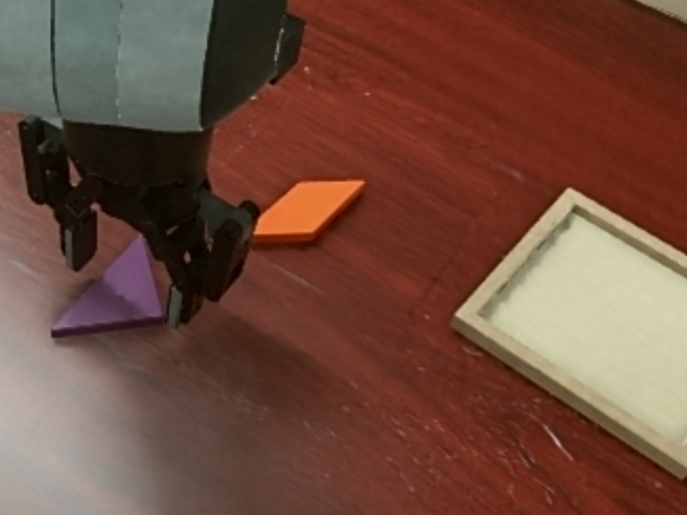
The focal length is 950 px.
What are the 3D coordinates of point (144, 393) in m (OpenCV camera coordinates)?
(-0.113, 0.078, 0.530)

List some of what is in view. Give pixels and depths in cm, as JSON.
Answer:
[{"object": "light wooden tangram tray", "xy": [652, 353], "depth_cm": 62.2}]

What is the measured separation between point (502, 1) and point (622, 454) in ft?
1.489

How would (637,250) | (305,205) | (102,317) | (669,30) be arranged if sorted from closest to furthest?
1. (102,317)
2. (305,205)
3. (637,250)
4. (669,30)

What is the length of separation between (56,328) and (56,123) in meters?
0.122

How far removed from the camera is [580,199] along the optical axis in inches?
27.34

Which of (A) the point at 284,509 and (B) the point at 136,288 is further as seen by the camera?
(B) the point at 136,288

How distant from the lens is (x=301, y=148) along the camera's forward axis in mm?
693

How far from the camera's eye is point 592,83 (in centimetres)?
81.3

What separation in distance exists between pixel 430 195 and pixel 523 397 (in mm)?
171

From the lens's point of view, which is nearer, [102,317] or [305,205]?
[102,317]

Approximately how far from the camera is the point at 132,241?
0.603m

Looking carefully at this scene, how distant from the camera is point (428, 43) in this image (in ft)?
2.652

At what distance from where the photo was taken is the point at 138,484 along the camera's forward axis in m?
0.492

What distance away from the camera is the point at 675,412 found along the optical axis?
0.594m

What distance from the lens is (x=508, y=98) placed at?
2.555 feet

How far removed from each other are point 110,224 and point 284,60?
0.637 ft

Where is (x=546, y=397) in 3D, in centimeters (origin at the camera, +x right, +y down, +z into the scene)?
(12.0, 8.5, 58.7)
